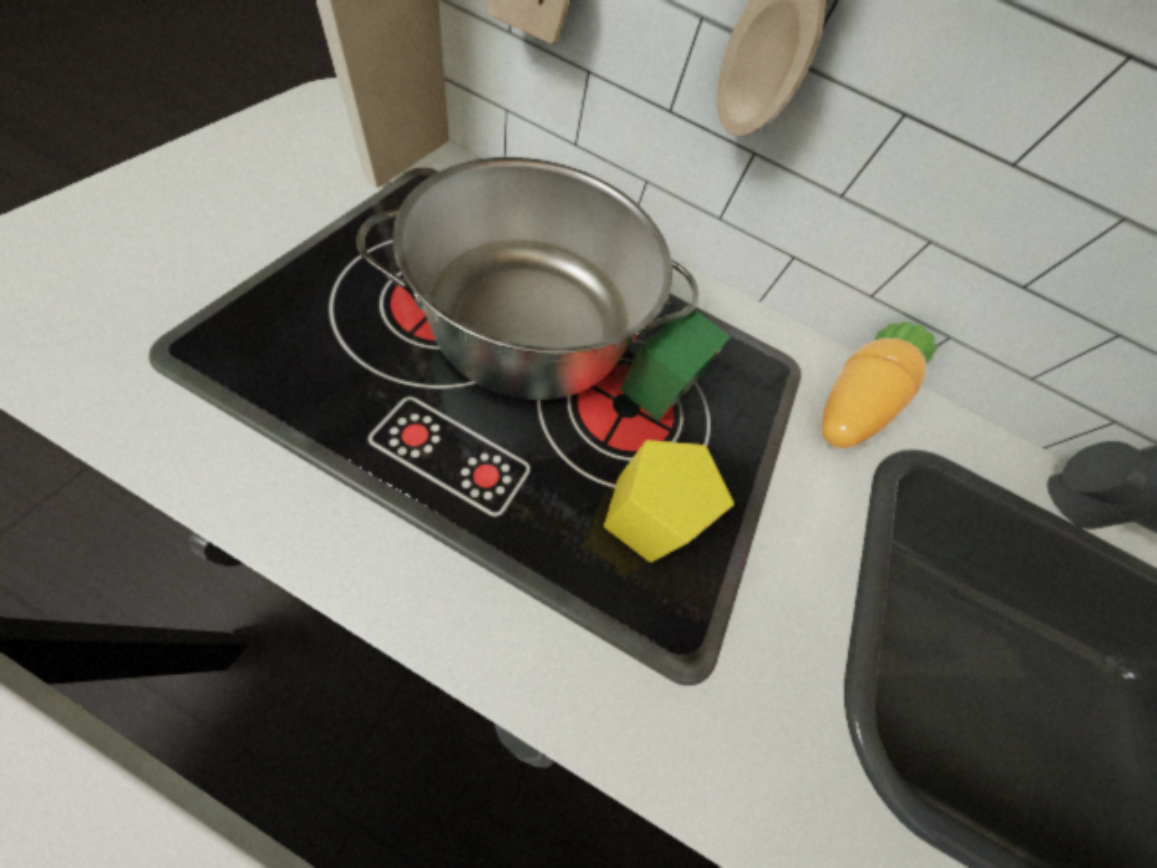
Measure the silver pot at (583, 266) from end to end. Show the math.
Real span: about 12.0 cm
Edge pixels: (452, 166), (608, 372)
Span in the image = sqrt((608 - 452)^2 + (372 - 166)^2) = 258 px
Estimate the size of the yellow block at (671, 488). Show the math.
Real span: about 5.1 cm
Edge pixels: (616, 535), (711, 455)
Span in the image = sqrt((711 - 616)^2 + (535 - 455)^2) = 124 px
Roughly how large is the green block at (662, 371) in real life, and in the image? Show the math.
Real span: about 5.2 cm
Edge pixels: (636, 403), (706, 319)
Span in the image = sqrt((706 - 636)^2 + (403 - 319)^2) = 109 px
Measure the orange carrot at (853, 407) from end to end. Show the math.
Real span: about 5.1 cm
Edge pixels: (824, 437), (896, 365)
Span in the image = sqrt((896 - 824)^2 + (437 - 365)^2) = 102 px
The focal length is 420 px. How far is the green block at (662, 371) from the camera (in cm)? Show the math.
Depth = focal length * real span / span in the image = 420 * 5.2 / 109 = 20.0 cm
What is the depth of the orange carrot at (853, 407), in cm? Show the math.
Depth = focal length * real span / span in the image = 420 * 5.1 / 102 = 21.0 cm
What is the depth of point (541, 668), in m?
0.155
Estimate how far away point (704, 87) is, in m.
0.204
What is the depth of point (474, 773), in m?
0.568
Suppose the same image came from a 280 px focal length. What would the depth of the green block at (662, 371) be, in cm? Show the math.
Depth = focal length * real span / span in the image = 280 * 5.2 / 109 = 13.4 cm
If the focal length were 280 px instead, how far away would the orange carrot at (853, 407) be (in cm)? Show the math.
Depth = focal length * real span / span in the image = 280 * 5.1 / 102 = 14.0 cm
